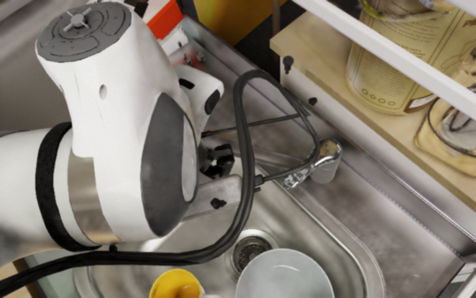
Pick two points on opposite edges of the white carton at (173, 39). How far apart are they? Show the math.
Actual size ≈ 4.2 cm
Edge pixels: (169, 32), (179, 48)
Size in pixels = sqrt((179 - 169)^2 + (48 - 32)^2) = 19 px
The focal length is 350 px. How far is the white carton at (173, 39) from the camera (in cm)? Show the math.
Depth = focal length * actual size / size in pixels = 350 * 4.2 / 19 = 77.4 cm
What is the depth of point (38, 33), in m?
0.851
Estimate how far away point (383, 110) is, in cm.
64.1
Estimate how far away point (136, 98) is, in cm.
23.9
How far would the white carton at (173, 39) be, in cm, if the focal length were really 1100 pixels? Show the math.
Depth = focal length * actual size / size in pixels = 1100 * 4.2 / 19 = 243.2 cm
